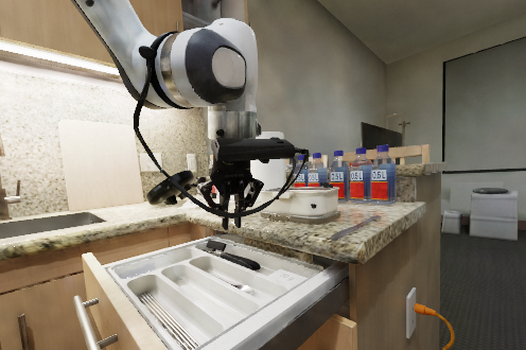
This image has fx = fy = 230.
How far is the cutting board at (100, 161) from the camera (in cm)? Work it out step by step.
Physical size: about 41.9 cm
Opposite edges: (95, 122), (106, 207)
Size in the image = sqrt((106 - 95)^2 + (207 - 122)^2) = 86 px
Depth = focal length * physical size / size in the image = 230 * 41.9 / 86 = 112.1 cm
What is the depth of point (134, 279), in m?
0.452
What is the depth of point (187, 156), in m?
1.429
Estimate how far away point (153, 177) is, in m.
1.295
